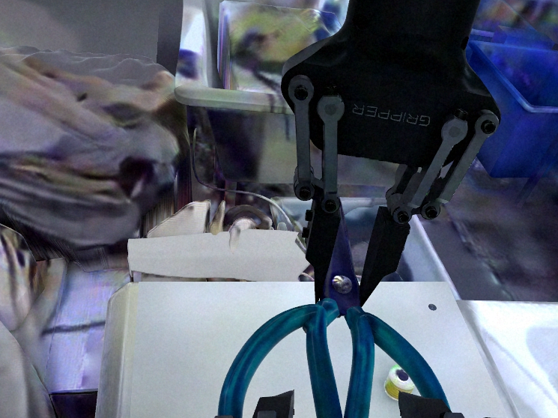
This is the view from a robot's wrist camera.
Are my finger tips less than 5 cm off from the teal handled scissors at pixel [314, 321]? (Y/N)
Y
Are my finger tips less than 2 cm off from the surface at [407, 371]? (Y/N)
N
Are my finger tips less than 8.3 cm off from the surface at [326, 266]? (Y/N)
Y
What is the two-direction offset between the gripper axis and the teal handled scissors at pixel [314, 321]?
left: 1.5 cm, then up: 3.1 cm
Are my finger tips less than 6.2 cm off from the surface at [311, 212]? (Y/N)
N
